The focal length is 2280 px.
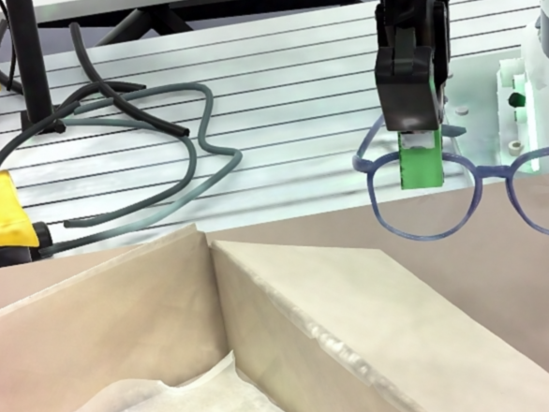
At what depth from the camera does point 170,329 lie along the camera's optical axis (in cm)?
137.0

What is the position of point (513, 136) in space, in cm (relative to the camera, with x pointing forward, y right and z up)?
(182.5, 19.1, 5.6)

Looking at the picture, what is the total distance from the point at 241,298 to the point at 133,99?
0.643 metres

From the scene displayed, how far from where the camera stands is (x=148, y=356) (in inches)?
53.94

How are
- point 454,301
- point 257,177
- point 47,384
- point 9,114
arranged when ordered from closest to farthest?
point 47,384 < point 454,301 < point 257,177 < point 9,114

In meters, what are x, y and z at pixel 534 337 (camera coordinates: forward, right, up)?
(1.406, 0.160, -0.081)

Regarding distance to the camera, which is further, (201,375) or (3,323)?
(201,375)

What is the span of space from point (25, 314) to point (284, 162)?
58.9cm

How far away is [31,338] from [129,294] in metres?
0.065

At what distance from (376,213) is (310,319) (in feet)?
0.279

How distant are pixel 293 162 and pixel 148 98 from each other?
0.173 meters

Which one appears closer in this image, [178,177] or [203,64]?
[178,177]

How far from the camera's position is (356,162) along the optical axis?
3.995 feet

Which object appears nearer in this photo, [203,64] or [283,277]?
[283,277]

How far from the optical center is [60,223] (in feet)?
6.005

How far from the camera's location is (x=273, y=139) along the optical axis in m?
1.899

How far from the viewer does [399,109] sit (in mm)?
1152

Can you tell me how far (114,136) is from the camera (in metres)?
1.929

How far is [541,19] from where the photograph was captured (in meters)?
1.729

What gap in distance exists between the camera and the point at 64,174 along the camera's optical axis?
1.888 metres

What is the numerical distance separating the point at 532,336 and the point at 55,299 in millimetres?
301

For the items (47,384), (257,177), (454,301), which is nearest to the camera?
(47,384)

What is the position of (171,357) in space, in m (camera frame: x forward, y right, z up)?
(1.380, -0.062, -0.091)
